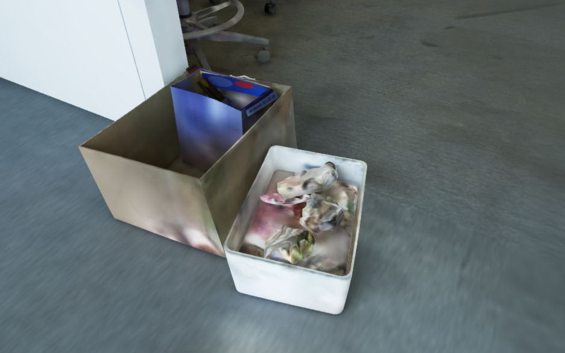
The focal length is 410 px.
Please tell me the depth of the grey chair near (x=192, y=36) as seen from the camera.
[A] 212 centimeters [B] 108 centimeters [C] 151 centimeters [D] 77 centimeters
Answer: C
Judging from the image, how far is the white rectangular bin near (x=301, y=244) from the grey chair near (x=192, y=36)?
[A] 101 centimeters [B] 308 centimeters [C] 176 centimeters
Answer: A
Could you tell me how far apart point (x=112, y=197) and point (x=249, y=268) really are?
[A] 46 centimeters [B] 76 centimeters [C] 28 centimeters [D] 124 centimeters
Answer: A
Do you think the white rectangular bin near (x=301, y=244) or point (x=383, y=145) is closer to the camera?
[A] the white rectangular bin near (x=301, y=244) [B] point (x=383, y=145)
Answer: A
What's the distance to point (x=529, y=300) from the camera position?
[A] 65 centimeters [B] 94 centimeters
Answer: B
Which is the far one, point (x=71, y=306) or point (x=376, y=90)?
[A] point (x=376, y=90) [B] point (x=71, y=306)
Answer: A
Estimate depth: point (x=249, y=268).
[A] 189 centimeters [B] 88 centimeters
Answer: B
